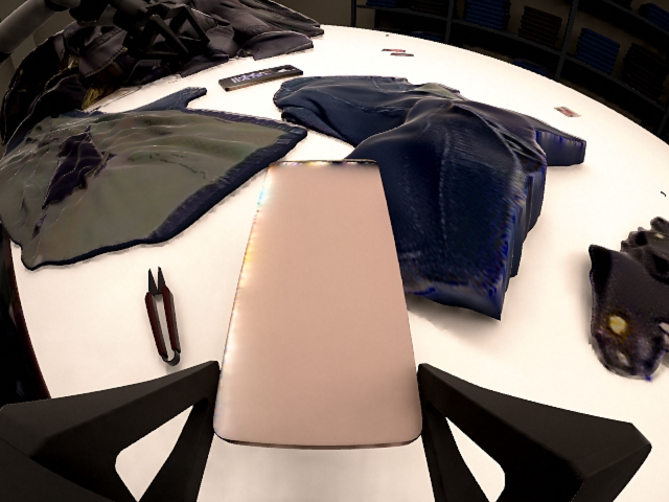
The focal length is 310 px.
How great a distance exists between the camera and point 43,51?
43.4 centimetres

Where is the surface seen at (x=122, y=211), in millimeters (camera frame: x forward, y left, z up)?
(267, 215, 40)

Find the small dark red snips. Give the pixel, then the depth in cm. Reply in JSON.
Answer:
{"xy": [155, 326], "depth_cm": 18.8}

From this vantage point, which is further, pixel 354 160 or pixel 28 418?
pixel 354 160

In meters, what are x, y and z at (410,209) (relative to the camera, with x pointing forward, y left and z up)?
(0.201, -0.050, 0.027)

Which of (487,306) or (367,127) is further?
(367,127)

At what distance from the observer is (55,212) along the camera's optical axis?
0.271 metres

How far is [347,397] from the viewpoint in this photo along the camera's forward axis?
94 mm

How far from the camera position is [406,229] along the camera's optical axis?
0.669 ft

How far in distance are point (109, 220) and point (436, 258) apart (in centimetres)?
30.3

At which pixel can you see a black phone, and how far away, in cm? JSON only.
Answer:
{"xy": [247, 81], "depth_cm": 52.4}

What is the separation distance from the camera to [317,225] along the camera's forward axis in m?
0.150

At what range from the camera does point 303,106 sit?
1.336 feet

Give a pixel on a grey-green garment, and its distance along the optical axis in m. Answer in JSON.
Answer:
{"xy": [155, 170], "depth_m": 0.305}

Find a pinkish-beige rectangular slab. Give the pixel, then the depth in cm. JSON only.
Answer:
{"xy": [295, 326], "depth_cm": 11.3}

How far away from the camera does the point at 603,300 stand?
189 millimetres

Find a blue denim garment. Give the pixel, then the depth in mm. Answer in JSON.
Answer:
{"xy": [454, 210], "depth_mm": 186}

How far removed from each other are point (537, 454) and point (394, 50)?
94.3 cm

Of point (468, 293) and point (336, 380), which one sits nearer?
point (336, 380)

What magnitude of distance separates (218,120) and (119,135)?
0.164 meters

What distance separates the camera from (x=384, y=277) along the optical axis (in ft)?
0.421

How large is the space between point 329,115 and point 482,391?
0.391 metres
